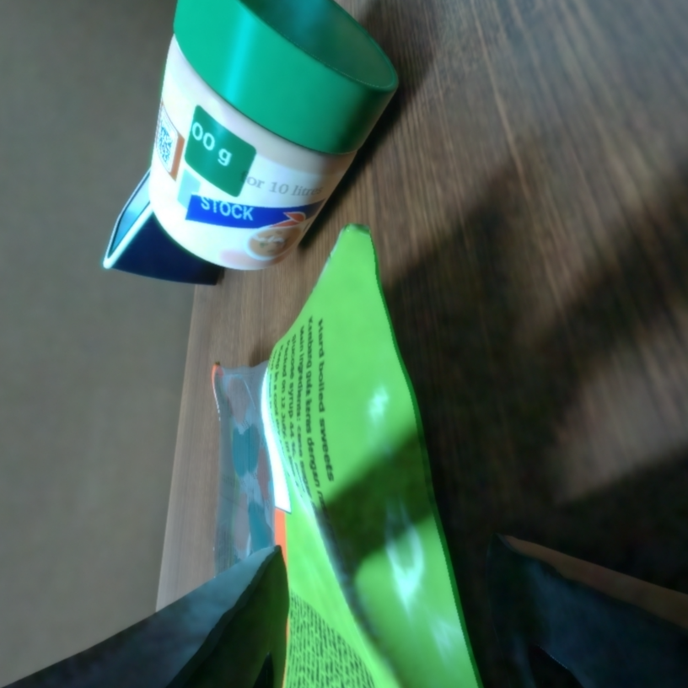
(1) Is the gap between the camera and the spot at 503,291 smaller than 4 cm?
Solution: No
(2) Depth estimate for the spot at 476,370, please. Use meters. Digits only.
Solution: 0.072
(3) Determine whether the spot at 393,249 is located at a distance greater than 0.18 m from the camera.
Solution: No
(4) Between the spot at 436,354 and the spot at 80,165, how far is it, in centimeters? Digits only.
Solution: 54.3
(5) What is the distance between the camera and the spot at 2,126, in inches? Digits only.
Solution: 14.7
